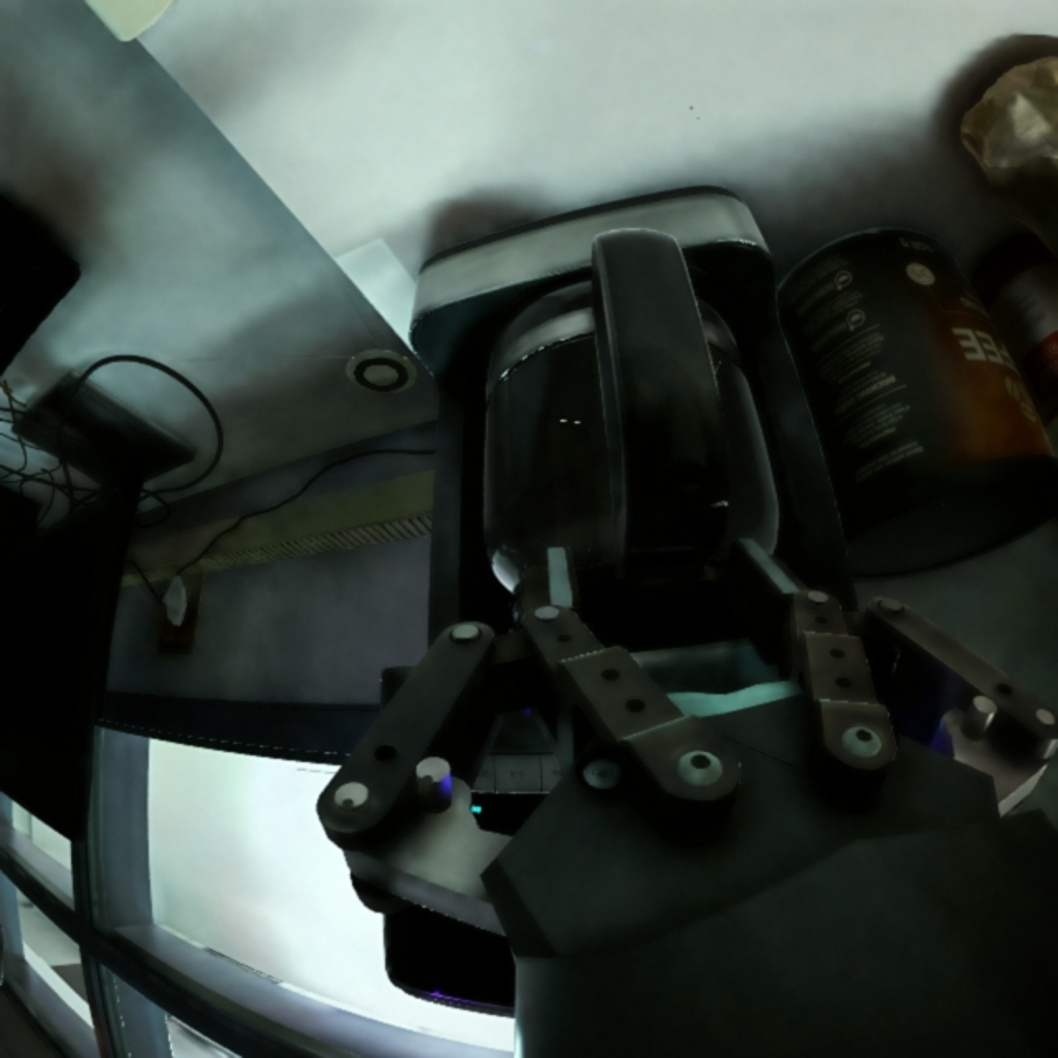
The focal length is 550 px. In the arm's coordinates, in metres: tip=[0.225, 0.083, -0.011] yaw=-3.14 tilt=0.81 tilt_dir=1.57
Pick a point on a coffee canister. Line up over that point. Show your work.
Coffee canister: pixel (979, 509)
Spot straight below the gripper: (647, 548)
Gap right in the image ≈ 0.195 m
Gap up in the image ≈ -0.046 m (measured in the arm's xy plane; from this camera angle, the point appears above the landing spot)
Image right, in the arm's axes = (cos(yaw), sin(yaw)) = (cos(-3.14), sin(-3.14)) = (-1.000, -0.002)
Image up, in the arm's axes = (-sin(yaw), cos(yaw)) = (0.002, -1.000)
Move = gap right · image right + gap up · image up = 0.195 · (-1.000, -0.002) + (-0.046) · (0.002, -1.000) = (-0.195, 0.046) m
Goal = tip + move = (0.225, 0.083) + (-0.195, 0.046) = (0.030, 0.129) m
Distance to move = √((-0.195)² + 0.046²) = 0.200 m
Lined up before the move (within 0.02 m)? 0.200 ≥ 0.02, so no
